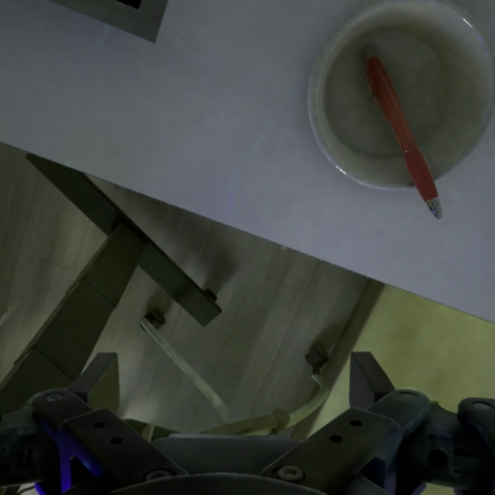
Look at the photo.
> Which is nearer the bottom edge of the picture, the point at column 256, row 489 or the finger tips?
the point at column 256, row 489
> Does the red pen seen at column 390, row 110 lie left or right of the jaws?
right
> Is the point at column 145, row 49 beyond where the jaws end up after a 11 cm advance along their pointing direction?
yes
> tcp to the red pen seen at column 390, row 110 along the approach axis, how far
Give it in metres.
0.183
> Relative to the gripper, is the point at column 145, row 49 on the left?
yes
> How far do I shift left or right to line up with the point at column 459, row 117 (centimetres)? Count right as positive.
+16.2
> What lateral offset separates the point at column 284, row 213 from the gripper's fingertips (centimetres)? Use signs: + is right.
+3.6
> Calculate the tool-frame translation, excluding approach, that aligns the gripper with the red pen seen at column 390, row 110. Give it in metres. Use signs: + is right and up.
(+0.107, +0.119)
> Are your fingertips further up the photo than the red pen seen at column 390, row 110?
no
